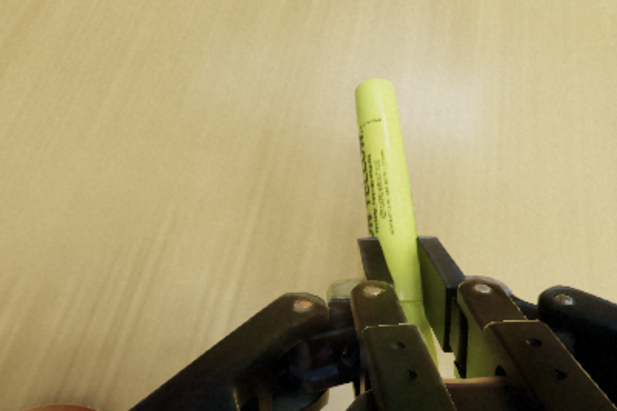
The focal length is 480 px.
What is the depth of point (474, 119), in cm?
26.0
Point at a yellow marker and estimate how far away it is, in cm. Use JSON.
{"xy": [374, 143], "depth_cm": 18.4}
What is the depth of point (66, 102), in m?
0.262
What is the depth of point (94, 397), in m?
0.196
